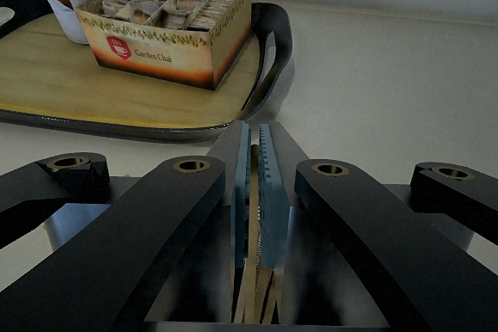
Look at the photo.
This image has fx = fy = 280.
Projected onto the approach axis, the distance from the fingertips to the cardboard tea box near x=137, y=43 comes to 24 centimetres.
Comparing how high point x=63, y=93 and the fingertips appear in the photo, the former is higher.
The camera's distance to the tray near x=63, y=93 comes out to 34 centimetres.
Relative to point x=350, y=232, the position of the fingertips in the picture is higher.
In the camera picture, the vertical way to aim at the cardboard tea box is up.
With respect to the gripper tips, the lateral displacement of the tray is 23 centimetres to the left.
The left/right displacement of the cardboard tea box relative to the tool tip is 13 centimetres to the left.
